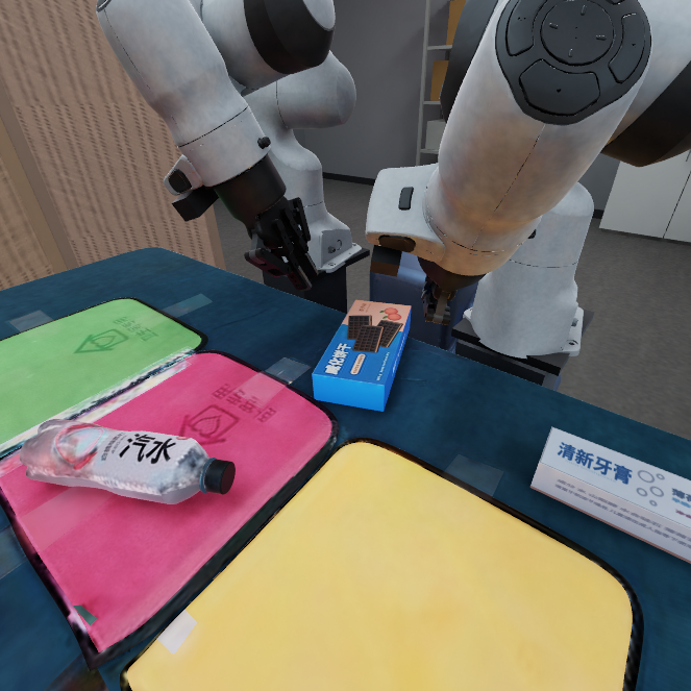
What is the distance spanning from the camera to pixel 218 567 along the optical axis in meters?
0.352

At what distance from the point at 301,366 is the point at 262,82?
36.3cm

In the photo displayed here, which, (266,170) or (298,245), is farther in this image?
(298,245)

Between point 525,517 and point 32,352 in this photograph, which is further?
point 32,352

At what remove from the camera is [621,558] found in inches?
13.65

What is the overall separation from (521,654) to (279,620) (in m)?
0.182

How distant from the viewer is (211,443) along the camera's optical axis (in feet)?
1.534

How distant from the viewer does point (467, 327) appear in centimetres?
64.1

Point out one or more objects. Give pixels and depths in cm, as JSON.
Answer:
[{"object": "green mat", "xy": [31, 387], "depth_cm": 56.4}]

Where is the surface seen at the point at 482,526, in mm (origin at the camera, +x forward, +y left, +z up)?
(372, -129, -170)

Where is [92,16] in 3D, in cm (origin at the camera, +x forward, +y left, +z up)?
(103.1, 68.2, 89.0)

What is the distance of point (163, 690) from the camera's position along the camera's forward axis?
0.936 ft

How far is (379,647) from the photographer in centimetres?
29.9

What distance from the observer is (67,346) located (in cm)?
64.7

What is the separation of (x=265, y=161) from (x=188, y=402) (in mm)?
321

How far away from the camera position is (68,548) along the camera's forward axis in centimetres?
37.1

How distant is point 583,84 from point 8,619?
0.526 metres
